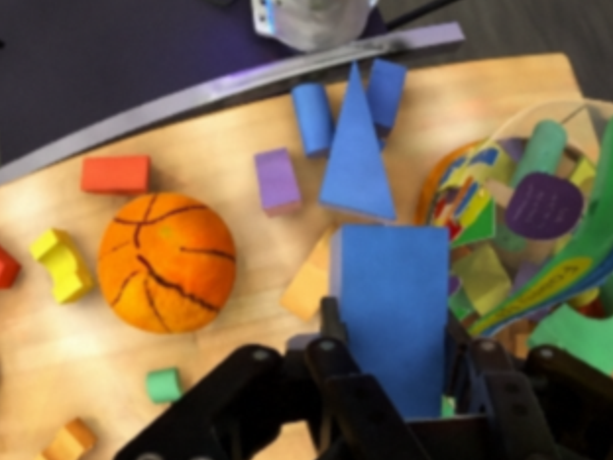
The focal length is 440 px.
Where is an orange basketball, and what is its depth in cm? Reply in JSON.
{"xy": [156, 276], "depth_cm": 35.5}
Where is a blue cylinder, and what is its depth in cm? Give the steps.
Location: (313, 99)
Endpoints: (307, 84), (323, 157)
Apparent span = √((323 − 307)² + (157 − 84)²) = 75 px
Actual span ≈ 7.9 cm
Depth = focal length × actual span ÷ apparent span = 440 × 7.9 ÷ 75 = 46.3 cm
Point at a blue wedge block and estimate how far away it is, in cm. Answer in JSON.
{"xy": [372, 199], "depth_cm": 39.6}
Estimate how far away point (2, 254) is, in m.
0.445
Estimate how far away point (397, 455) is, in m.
0.073
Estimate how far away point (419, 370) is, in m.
0.141
